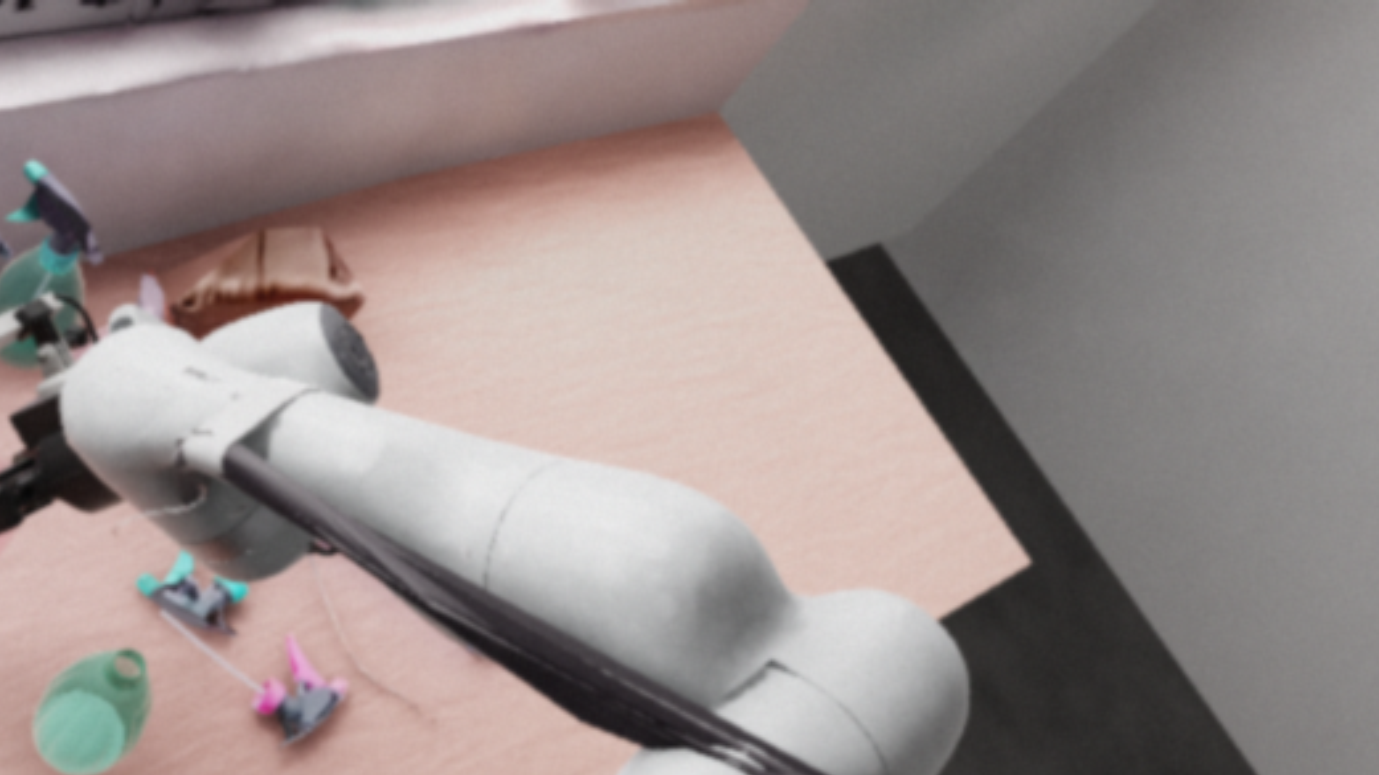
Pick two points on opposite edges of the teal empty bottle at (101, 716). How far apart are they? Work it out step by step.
Physical size ≈ 8.1 cm
Endpoints: (58, 673), (133, 748)
Apparent size = √((133 - 58)² + (748 - 673)²) = 106 px
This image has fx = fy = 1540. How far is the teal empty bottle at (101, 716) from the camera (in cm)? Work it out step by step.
Distance = focal length · physical size / apparent size = 1540 · 8.1 / 106 = 117.7 cm
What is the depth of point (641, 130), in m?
2.03
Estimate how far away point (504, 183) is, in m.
1.84
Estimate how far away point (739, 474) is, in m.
1.78
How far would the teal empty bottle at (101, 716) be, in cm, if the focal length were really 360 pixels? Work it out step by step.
Distance = focal length · physical size / apparent size = 360 · 8.1 / 106 = 27.5 cm
